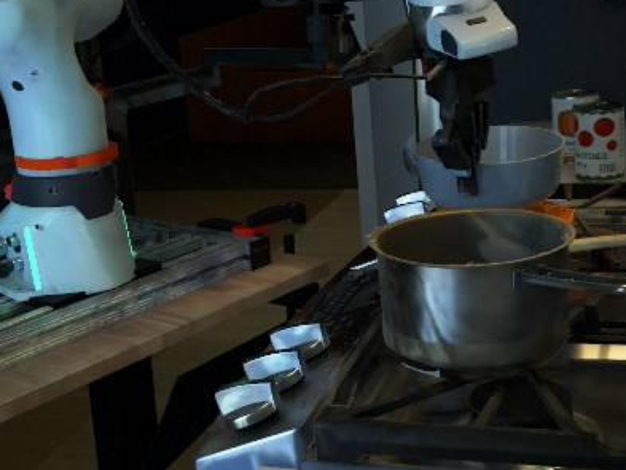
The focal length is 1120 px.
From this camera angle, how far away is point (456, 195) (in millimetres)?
1296

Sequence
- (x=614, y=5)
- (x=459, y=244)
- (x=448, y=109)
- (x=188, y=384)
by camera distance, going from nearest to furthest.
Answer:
(x=459, y=244), (x=448, y=109), (x=188, y=384), (x=614, y=5)

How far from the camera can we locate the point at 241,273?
148.8 centimetres

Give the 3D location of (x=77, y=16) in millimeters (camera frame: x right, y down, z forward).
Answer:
(-263, -243, 1252)

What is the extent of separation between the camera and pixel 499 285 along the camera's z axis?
0.886 meters

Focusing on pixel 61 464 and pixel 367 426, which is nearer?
pixel 367 426

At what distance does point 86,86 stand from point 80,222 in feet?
0.510

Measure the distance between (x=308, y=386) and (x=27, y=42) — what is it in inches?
19.47

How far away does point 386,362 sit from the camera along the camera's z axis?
0.994 metres

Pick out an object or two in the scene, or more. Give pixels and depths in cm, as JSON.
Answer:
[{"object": "steel pot", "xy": [510, 282], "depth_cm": 88.7}]

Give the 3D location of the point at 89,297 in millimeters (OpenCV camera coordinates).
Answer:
(-260, 72, 1302)

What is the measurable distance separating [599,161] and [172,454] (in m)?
0.783

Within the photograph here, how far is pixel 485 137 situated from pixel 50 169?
0.496m

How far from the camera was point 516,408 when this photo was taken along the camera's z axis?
0.954 metres

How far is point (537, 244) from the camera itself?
100.8 cm

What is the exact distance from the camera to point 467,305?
0.891 metres

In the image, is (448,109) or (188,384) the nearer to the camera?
(448,109)

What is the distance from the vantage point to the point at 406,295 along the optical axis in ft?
3.008
